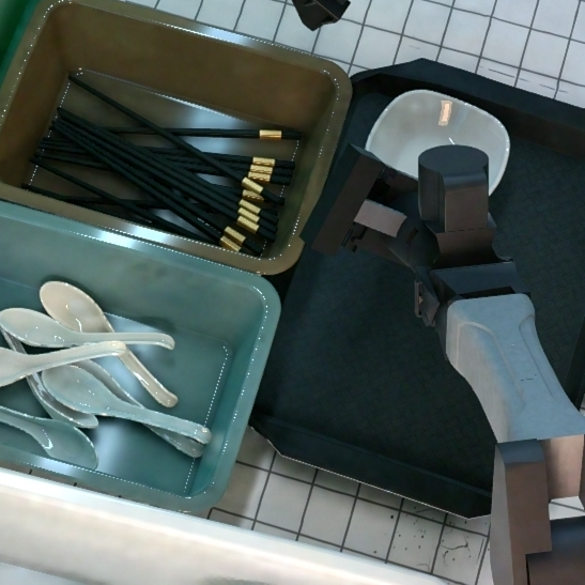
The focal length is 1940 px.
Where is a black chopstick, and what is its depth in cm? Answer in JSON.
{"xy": [151, 171], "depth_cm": 181.8}
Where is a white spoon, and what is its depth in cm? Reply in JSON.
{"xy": [61, 379], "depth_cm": 172.2}
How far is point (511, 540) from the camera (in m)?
1.334
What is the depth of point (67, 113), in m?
1.846
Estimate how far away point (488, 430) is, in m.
1.731
